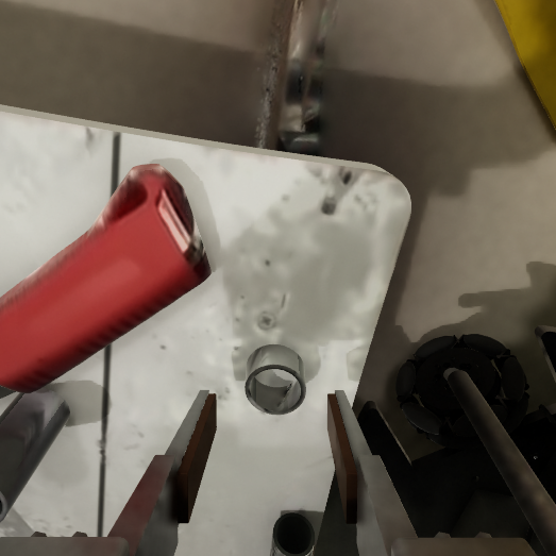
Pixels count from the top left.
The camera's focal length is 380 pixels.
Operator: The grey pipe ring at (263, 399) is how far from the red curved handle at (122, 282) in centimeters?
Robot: 7.9
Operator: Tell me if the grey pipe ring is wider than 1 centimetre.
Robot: yes
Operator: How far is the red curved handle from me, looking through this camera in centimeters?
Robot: 14.3
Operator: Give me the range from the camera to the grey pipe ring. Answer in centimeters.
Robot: 16.7
